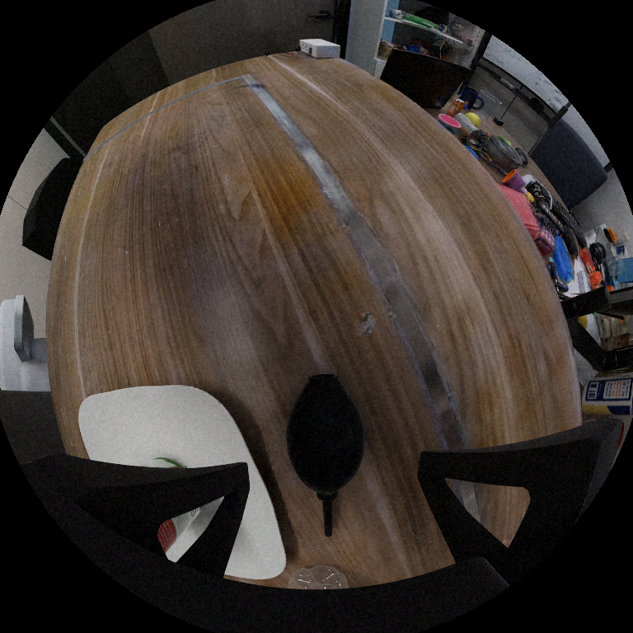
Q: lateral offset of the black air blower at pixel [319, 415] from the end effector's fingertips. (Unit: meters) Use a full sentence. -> With respect to the gripper tips, the lateral displacement of the black air blower is 0.006 m to the left.
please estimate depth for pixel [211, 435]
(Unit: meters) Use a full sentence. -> Pixel [211, 435] appears at a camera distance of 0.149 m.
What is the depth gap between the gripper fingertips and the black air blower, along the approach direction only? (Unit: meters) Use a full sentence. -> The black air blower lies ahead of the gripper tips, along the gripper axis, by 0.041 m.
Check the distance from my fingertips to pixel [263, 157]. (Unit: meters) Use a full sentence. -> The straight-line distance between the gripper tips and pixel [263, 157] is 0.302 m.
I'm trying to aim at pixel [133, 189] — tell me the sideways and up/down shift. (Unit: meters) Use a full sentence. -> Getting the TCP in line with pixel [133, 189] takes 0.272 m to the left and 0.267 m up.
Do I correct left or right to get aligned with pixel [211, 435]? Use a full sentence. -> With the gripper as reference, pixel [211, 435] sits to the left.
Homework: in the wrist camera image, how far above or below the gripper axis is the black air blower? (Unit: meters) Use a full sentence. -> Seen from the wrist camera, the black air blower sits off the gripper axis vertically, at 0.016 m up.
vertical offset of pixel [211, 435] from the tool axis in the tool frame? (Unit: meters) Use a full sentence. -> In the tool frame, the vertical correction needed to align with pixel [211, 435] is 0.017 m down.
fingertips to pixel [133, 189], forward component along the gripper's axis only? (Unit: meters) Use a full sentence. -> Along the tool axis, pixel [133, 189] sits beyond the tool tip by 0.104 m.
